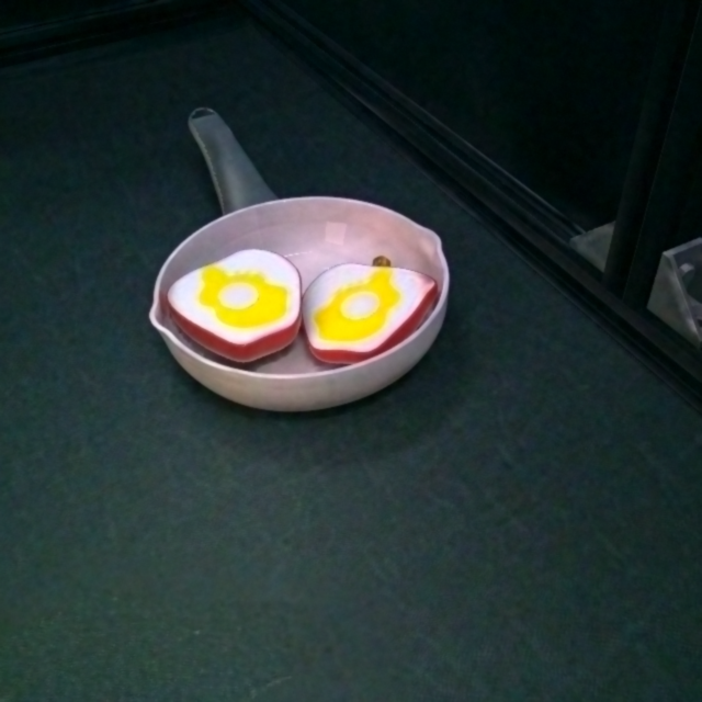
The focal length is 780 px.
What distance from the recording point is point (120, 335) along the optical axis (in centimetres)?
33.9

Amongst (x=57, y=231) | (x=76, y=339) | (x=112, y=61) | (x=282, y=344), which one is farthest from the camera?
(x=112, y=61)

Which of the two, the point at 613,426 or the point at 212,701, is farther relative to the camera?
the point at 613,426

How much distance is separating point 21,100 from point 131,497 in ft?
1.129

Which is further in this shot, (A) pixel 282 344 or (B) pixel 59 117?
(B) pixel 59 117

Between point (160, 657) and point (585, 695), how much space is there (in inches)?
4.87

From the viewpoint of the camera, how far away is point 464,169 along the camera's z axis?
1.280ft

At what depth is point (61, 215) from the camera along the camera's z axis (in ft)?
1.340

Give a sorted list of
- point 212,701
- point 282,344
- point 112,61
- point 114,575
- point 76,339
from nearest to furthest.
point 212,701, point 114,575, point 282,344, point 76,339, point 112,61

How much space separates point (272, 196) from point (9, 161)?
18.8 cm

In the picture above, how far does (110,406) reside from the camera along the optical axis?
30.8cm

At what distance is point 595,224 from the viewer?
35.5 centimetres

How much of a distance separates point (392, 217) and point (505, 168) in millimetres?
94

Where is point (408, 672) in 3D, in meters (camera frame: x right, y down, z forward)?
(0.017, 0.093, 0.227)

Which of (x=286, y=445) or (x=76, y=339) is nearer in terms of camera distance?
(x=286, y=445)

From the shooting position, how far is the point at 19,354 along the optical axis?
332 mm

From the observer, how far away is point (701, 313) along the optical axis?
0.293m

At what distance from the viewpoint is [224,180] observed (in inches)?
14.46

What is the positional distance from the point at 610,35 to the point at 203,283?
186mm

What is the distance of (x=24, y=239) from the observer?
394 millimetres

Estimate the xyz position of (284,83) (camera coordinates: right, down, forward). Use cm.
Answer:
(-4.3, -17.5, 51.1)

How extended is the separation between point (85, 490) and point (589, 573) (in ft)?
0.573

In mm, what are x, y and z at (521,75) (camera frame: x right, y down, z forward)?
(78, -126, 357)
